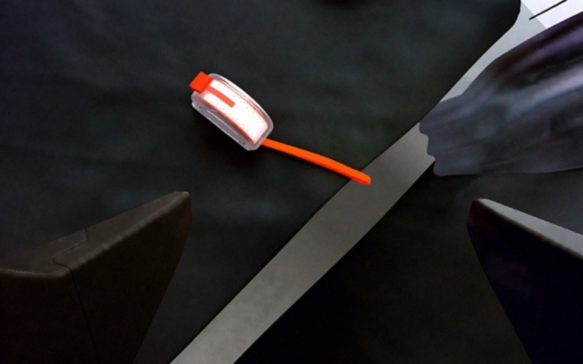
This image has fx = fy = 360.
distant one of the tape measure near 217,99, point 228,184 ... point 228,184
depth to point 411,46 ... 32.1 cm
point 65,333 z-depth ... 6.3 cm
